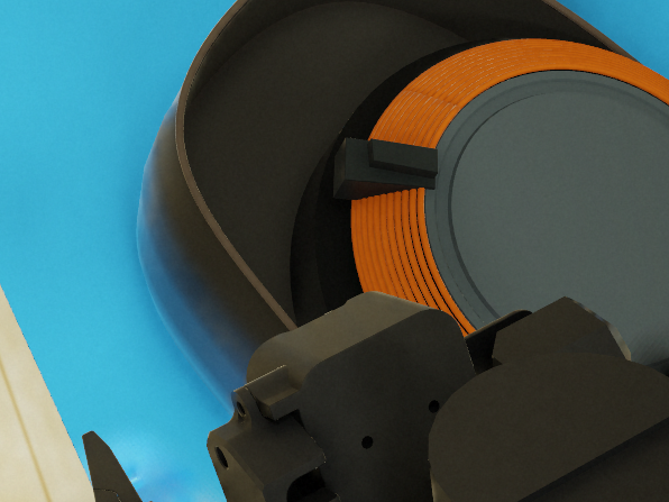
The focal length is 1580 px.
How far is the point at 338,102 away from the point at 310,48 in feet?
0.10

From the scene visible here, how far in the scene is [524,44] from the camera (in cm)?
71.9

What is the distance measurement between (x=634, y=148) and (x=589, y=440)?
15.35 inches

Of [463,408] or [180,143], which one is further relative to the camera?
[180,143]

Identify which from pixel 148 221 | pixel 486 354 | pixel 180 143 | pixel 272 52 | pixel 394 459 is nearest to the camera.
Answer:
pixel 394 459

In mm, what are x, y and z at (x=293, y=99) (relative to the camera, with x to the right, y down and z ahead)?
(-20, -73, 757)

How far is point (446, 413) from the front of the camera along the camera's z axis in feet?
1.10

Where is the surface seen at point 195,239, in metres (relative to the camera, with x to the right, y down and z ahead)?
(-0.059, -0.005, 0.672)

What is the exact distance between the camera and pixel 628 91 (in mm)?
708

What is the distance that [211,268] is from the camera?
2.204 feet

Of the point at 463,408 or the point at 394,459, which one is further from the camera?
the point at 394,459

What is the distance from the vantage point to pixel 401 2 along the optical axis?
78.6cm

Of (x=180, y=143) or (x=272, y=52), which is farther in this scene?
(x=272, y=52)

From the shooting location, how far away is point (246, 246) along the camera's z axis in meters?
0.72

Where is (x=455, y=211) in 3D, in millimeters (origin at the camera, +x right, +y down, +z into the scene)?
(50, -16, 663)

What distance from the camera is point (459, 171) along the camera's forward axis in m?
0.67

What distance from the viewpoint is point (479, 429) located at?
330mm

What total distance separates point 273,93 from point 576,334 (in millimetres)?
325

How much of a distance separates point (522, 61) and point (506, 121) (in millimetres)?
35

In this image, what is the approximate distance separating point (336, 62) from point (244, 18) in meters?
0.07

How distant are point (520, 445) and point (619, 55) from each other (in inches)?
17.21

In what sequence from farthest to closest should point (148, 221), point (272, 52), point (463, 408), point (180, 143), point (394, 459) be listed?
point (272, 52), point (148, 221), point (180, 143), point (394, 459), point (463, 408)

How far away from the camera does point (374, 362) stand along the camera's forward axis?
1.271ft
